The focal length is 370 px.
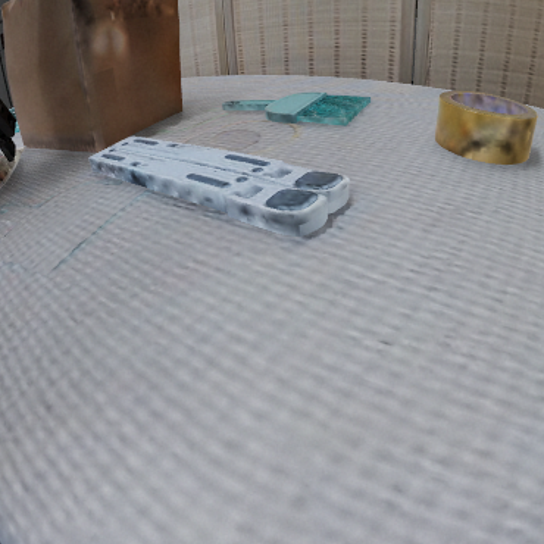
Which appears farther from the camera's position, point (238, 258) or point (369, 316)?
point (238, 258)

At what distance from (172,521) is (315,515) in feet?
0.157

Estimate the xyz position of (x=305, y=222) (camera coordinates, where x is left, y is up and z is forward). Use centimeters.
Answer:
(-1.9, 2.8, 21.2)

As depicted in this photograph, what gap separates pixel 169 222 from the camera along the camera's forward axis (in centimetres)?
25.0

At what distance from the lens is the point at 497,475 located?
95 mm

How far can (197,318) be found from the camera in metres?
0.176

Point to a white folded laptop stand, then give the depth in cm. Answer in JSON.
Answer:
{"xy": [238, 184], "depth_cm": 24.8}

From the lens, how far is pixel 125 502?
0.357ft

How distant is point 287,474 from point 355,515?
1.04 inches

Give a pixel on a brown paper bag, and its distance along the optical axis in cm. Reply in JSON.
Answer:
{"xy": [102, 8], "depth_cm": 32.7}

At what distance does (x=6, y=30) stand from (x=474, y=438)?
75.9 centimetres

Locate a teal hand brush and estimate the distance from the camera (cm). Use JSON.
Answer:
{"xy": [338, 113], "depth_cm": 38.5}

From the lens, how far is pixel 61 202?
12.32 inches

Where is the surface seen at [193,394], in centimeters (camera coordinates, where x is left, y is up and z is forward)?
(3.3, -4.9, 14.3)

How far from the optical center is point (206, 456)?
0.121 metres

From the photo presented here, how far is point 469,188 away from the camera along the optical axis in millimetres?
243

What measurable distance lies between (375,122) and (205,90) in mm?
387

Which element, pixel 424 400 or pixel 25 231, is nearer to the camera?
pixel 424 400

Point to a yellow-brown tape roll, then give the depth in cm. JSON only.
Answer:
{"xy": [507, 141], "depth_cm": 25.8}

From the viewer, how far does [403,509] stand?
0.095 metres
